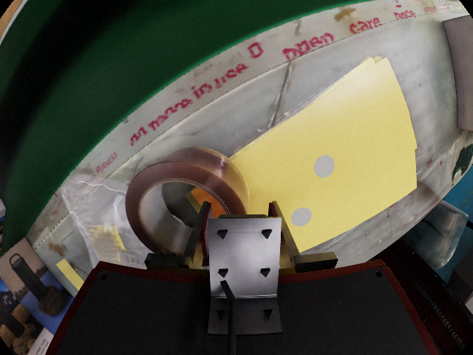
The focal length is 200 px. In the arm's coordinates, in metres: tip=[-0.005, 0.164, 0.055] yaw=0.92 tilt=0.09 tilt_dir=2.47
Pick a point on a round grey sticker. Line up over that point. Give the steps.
Round grey sticker: at (302, 217)
Spot straight below the gripper: (239, 197)
Error right in the picture ≈ 0.072 m
Error up in the picture ≈ -0.025 m
Picture right, in the arm's axes = (cos(yaw), sin(yaw)) = (cos(0.92), sin(0.92)) = (0.606, 0.796)
Picture up, in the arm's axes = (-sin(yaw), cos(yaw)) = (-0.796, 0.606)
Move = error right · picture right + error up · picture up = 0.072 · (0.606, 0.796) + (-0.025) · (-0.796, 0.606) = (0.064, 0.042) m
Goal = tip + move = (-0.005, 0.164) + (0.064, 0.042) = (0.059, 0.206) m
Distance to move = √(0.064² + 0.042²) = 0.077 m
Lined up already (within 0.02 m)? 0.077 ≥ 0.02, so no
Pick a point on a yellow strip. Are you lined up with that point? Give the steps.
Yellow strip: at (77, 282)
Spot straight below the gripper: (239, 197)
Error right in the picture ≈ -0.331 m
Error up in the picture ≈ -0.206 m
Picture right, in the arm's axes = (cos(yaw), sin(yaw)) = (cos(0.92), sin(0.92)) = (0.606, 0.796)
Picture up, in the arm's axes = (-sin(yaw), cos(yaw)) = (-0.796, 0.606)
Move = error right · picture right + error up · picture up = -0.331 · (0.606, 0.796) + (-0.206) · (-0.796, 0.606) = (-0.037, -0.388) m
Goal = tip + move = (-0.005, 0.164) + (-0.037, -0.388) = (-0.042, -0.224) m
Distance to move = √((-0.037)² + (-0.388)²) = 0.390 m
Lined up (within 0.02 m)? 0.390 ≥ 0.02, so no
